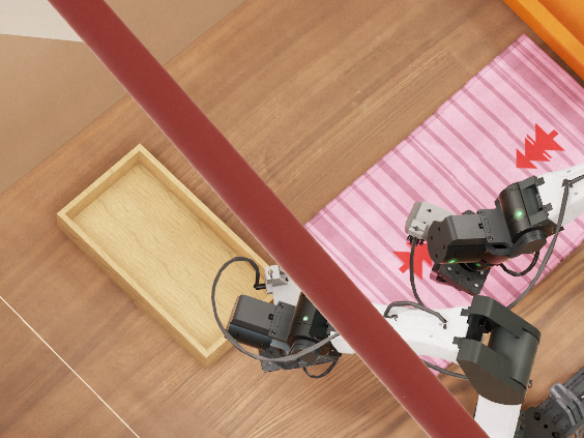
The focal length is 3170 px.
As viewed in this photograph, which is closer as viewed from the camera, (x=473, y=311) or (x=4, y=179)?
(x=473, y=311)

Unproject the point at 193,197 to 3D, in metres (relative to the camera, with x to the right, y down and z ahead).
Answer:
(-0.138, -0.030, 4.421)

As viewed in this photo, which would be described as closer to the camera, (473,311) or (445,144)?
(473,311)

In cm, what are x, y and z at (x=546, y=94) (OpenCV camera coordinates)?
(36.6, -17.9, 456.1)

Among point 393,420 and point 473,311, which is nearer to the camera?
point 473,311

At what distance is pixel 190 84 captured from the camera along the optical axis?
4544 millimetres

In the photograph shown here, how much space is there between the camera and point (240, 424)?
4328 mm

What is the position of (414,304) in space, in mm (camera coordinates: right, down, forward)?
(152, 106, 3909)

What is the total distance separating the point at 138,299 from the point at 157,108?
1.952 m

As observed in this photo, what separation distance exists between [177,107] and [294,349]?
1570 mm

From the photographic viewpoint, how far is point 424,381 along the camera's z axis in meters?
2.350

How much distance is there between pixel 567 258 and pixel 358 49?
17.23 inches

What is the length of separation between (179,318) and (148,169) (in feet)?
0.755

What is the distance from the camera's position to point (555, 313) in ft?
14.507

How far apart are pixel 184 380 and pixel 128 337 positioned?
0.100m

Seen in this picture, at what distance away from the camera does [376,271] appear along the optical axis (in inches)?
174.38

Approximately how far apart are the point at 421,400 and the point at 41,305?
6.855 ft

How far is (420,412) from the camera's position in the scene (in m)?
2.346

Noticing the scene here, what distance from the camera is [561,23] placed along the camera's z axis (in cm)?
461.2

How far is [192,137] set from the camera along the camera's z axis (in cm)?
242.7

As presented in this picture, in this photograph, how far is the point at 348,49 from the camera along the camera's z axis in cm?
458.2
